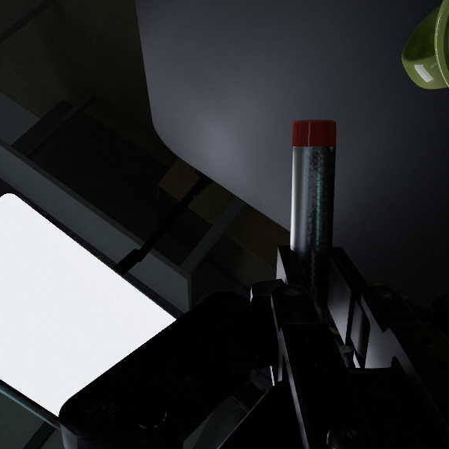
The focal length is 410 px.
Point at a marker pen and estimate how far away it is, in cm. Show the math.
Position in the image: (314, 189)
Edge pixels: (290, 222), (332, 223)
Apparent span = √((332 - 290)² + (223 - 222)²) = 42 px
Actual span ≈ 1.6 cm
Depth = focal length × actual span / apparent span = 410 × 1.6 / 42 = 15.6 cm
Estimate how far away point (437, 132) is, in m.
0.310
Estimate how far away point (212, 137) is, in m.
0.518
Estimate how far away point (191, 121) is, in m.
0.517
